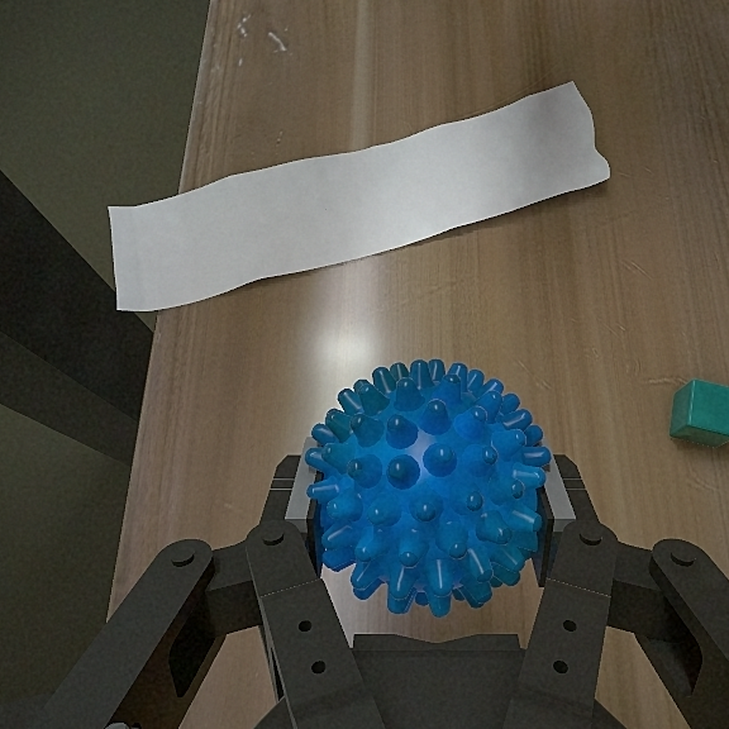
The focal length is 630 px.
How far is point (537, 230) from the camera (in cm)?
39.5
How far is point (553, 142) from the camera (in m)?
0.403
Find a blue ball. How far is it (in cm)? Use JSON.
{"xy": [430, 470], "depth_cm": 14.4}
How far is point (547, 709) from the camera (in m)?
0.096
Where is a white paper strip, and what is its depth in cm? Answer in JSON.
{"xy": [238, 211], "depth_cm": 39.2}
